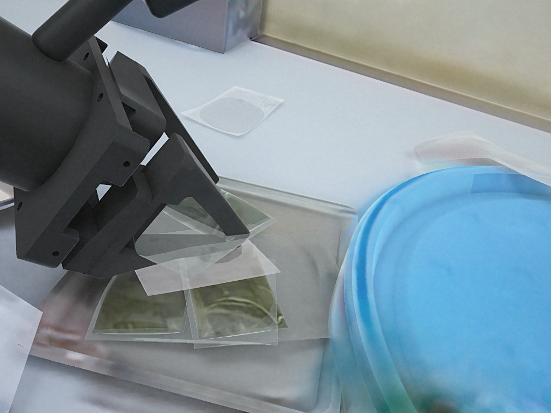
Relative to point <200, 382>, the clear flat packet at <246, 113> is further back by 229 millimeters.
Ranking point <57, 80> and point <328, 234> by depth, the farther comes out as point <328, 234>.
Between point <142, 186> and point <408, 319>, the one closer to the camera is point <142, 186>.
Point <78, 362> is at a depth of 198 millimeters.
